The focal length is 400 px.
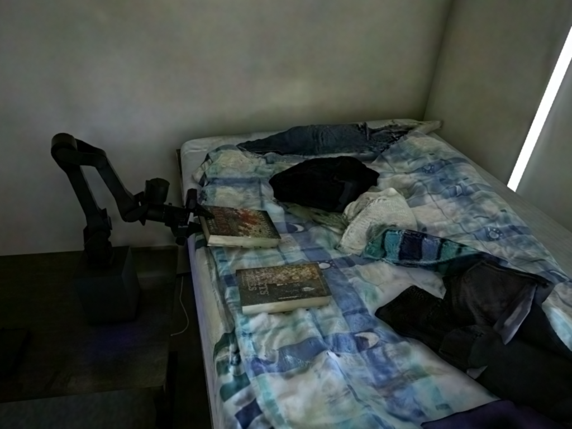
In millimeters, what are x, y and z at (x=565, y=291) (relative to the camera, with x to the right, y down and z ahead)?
(747, 207, 1075)

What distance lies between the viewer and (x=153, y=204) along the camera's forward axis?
1.213 meters

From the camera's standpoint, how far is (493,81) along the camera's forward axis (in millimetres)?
1869

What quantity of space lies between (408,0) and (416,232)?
1.331 meters

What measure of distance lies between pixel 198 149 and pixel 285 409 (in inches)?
55.96

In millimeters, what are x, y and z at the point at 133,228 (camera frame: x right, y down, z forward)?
(-865, 81, 2278)

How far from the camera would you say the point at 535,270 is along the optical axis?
1148 mm

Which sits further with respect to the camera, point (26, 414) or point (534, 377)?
point (26, 414)

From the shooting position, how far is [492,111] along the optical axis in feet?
6.210

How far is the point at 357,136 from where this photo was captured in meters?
1.886

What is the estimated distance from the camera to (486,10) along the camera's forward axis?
1860mm

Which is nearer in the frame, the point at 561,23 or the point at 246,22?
the point at 561,23

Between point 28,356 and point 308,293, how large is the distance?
85.8cm

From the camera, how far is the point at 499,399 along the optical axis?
2.964 feet

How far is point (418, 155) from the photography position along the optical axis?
1.817m

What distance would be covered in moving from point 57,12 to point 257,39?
0.836m

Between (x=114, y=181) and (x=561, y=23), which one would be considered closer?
(x=114, y=181)

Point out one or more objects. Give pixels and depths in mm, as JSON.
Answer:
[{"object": "white cloth", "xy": [391, 209], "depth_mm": 1393}, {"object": "green cloth", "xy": [335, 219], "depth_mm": 1429}, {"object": "dark grey jacket", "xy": [489, 296], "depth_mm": 1004}, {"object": "book", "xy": [248, 231], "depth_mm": 1283}, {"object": "black clothing", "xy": [308, 177], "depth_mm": 1444}, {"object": "teal striped cloth", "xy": [412, 252], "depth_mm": 1257}]
